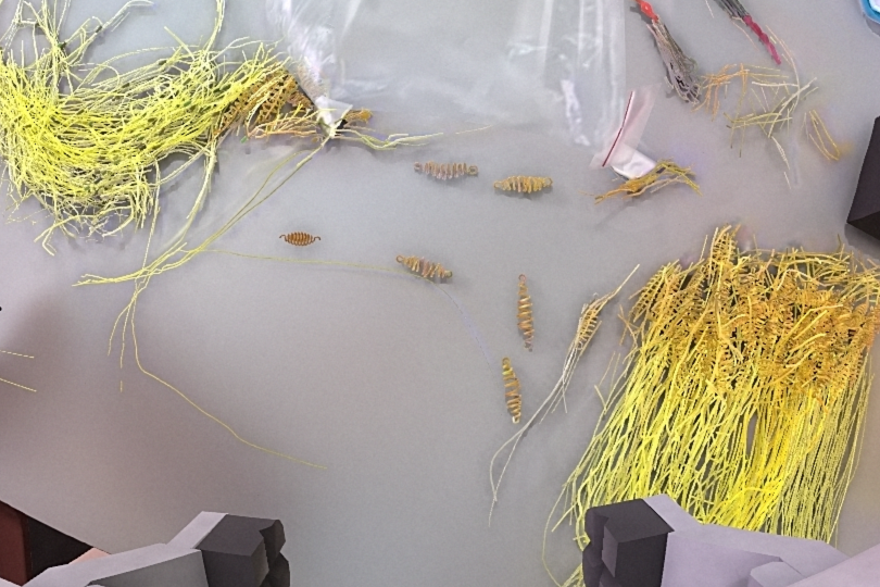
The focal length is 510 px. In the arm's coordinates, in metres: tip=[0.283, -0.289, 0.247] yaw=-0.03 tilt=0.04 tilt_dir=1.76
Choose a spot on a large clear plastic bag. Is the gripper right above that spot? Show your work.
Large clear plastic bag: at (391, 44)
Going straight down, the gripper lands at: (435, 390)
Error right in the picture ≈ -0.015 m
Error up in the picture ≈ 0.179 m
Picture right, in the arm's axes = (cos(yaw), sin(yaw)) = (cos(-0.03), sin(-0.03)) = (1.000, -0.030)
Picture up, in the arm's axes = (-sin(yaw), cos(yaw)) = (0.030, 1.000)
Move = error right × picture right + error up × picture up = -0.015 × (1.000, -0.030) + 0.179 × (0.030, 1.000) = (-0.010, 0.179) m
Goal = tip + move = (0.283, -0.289) + (-0.010, 0.179) = (0.273, -0.110) m
Distance to move = √((-0.010)² + 0.179²) = 0.179 m
Lined up (within 0.02 m)? 0.179 ≥ 0.02, so no
